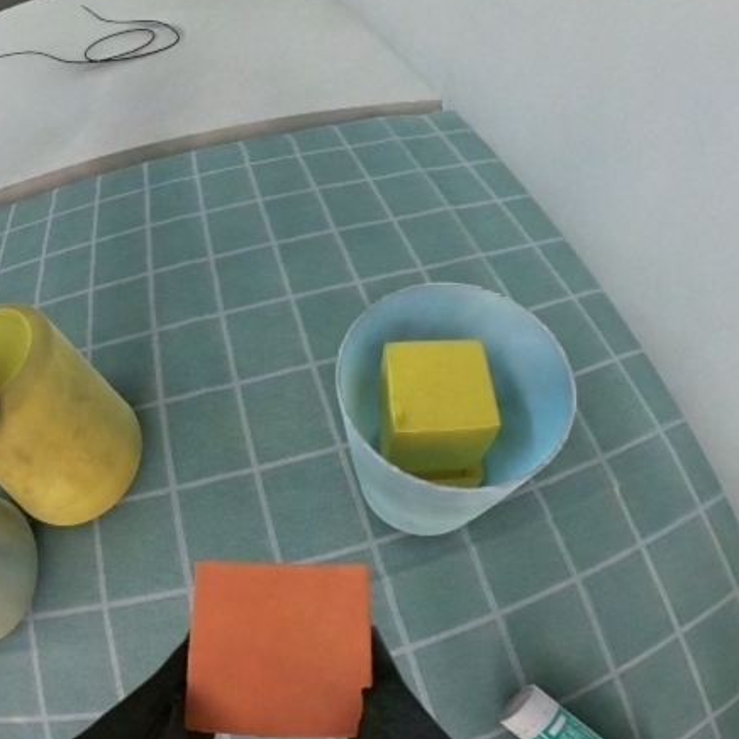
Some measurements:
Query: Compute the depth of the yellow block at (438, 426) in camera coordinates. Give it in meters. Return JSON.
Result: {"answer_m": 0.155}
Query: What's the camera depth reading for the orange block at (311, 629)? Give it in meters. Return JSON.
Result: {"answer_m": 0.088}
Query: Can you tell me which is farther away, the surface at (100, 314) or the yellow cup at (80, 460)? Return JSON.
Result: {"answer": "surface at (100, 314)"}
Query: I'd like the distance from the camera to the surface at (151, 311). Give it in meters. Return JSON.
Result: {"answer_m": 0.269}
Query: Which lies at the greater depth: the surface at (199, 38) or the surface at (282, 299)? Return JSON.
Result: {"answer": "surface at (199, 38)"}
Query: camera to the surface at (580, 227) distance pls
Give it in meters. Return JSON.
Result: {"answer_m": 0.300}
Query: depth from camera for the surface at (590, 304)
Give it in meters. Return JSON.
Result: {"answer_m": 0.284}
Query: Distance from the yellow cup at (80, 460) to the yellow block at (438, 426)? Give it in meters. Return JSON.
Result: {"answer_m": 0.138}
